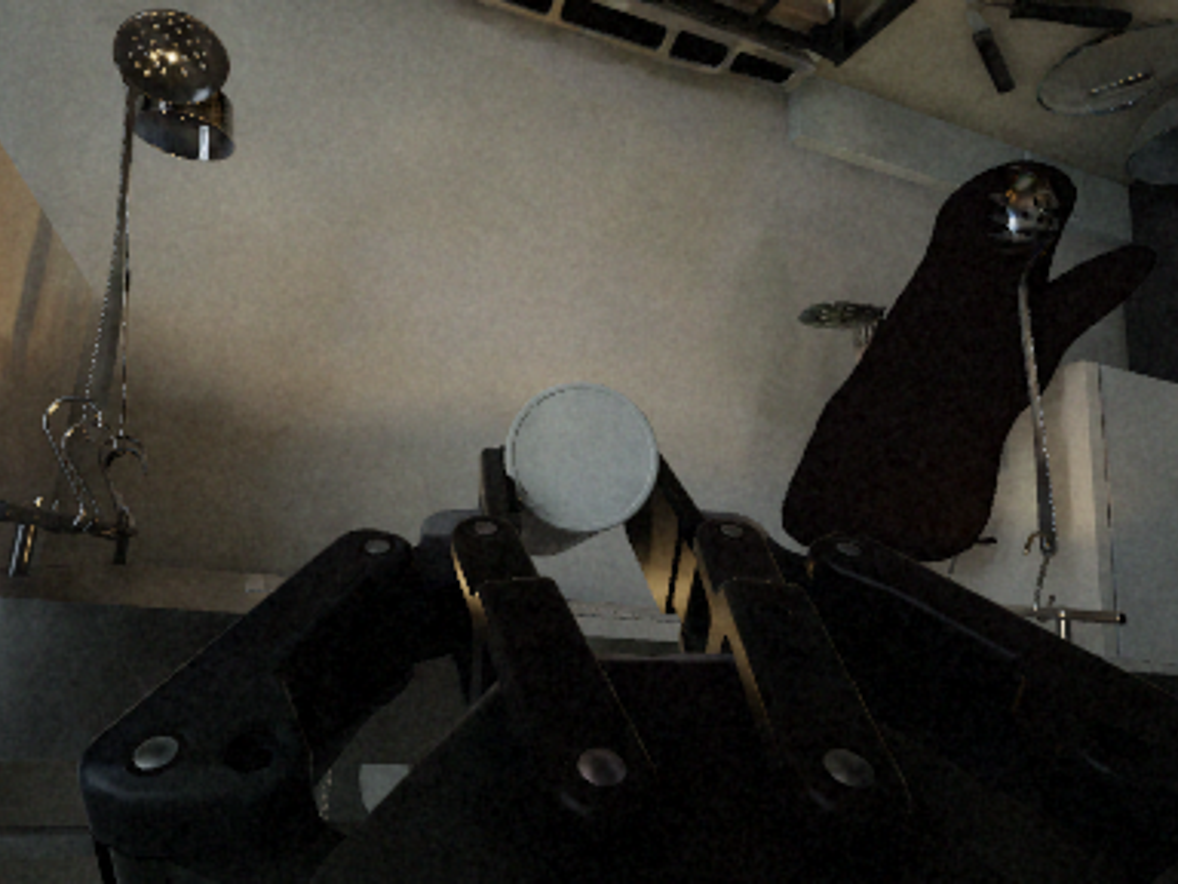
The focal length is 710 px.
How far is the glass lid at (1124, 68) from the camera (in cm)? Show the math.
Physical span: about 10.5 cm
Edge pixels: (1112, 31), (1137, 106)
Apparent span = sqrt((1137 - 1112)^2 + (106 - 31)^2) = 79 px
Depth = focal length * physical span / apparent span = 710 * 10.5 / 79 = 94.4 cm
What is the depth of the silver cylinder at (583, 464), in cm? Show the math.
Physical span: about 3.3 cm
Edge pixels: (565, 384), (599, 533)
Apparent span = sqrt((599 - 565)^2 + (533 - 384)^2) = 153 px
Depth = focal length * physical span / apparent span = 710 * 3.3 / 153 = 15.3 cm
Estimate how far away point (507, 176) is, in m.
0.856
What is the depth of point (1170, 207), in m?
1.137
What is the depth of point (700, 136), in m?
0.957
